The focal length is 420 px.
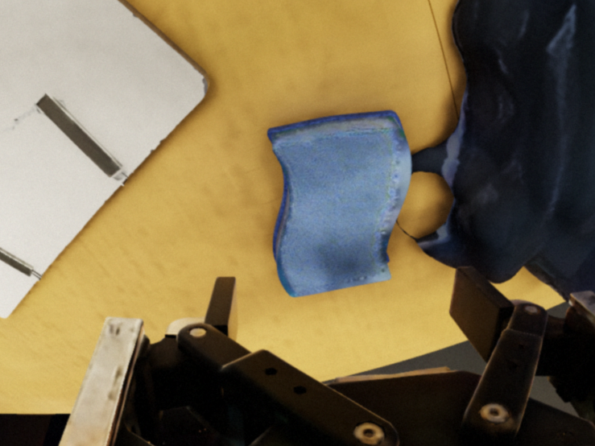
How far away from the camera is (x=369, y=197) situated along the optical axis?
22.3cm

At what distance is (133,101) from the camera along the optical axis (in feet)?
0.641

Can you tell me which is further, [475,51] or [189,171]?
[189,171]

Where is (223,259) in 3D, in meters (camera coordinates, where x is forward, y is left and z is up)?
(0.276, 0.049, -0.024)

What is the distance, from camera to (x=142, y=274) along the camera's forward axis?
283 mm

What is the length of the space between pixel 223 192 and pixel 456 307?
14.5 cm

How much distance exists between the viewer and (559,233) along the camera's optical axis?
0.677ft

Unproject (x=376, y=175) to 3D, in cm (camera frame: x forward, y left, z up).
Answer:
(21.5, -4.1, 2.4)

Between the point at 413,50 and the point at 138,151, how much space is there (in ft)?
0.503

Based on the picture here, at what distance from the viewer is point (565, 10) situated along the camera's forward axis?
128 mm

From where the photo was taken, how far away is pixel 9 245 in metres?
0.256

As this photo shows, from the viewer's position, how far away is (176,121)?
204 millimetres

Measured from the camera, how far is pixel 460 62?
0.651ft

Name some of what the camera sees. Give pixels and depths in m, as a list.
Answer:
- blue sponge (357, 217): 0.230 m

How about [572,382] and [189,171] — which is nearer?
[572,382]

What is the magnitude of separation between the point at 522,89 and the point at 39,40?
231 millimetres

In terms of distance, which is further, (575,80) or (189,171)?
(189,171)

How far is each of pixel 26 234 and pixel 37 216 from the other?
0.90 inches
